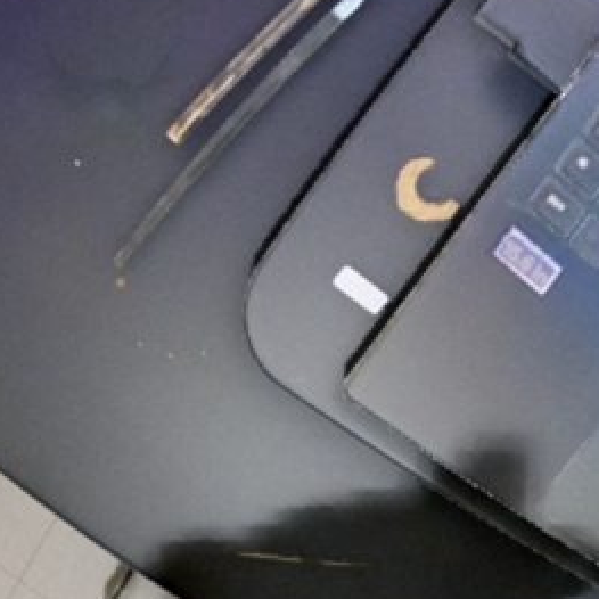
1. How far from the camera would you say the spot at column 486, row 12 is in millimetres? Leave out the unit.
219
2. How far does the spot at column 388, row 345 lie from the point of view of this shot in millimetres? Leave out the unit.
233
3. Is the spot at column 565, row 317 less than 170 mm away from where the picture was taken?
no
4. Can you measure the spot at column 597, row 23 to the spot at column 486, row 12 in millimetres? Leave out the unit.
45
